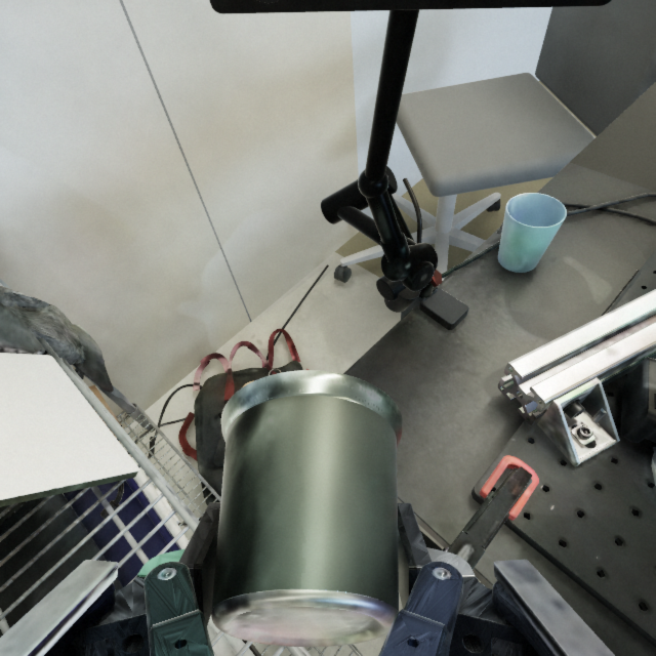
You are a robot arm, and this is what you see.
Looking through the wrist camera, the vertical separation between the gripper's forward line and the light blue cup is 129 millimetres up.
Measured left/right from the fingertips, the light blue cup sits 195 millimetres to the right.
The forward distance from the fingertips along the gripper's pointing direction to the light blue cup is 255 millimetres.
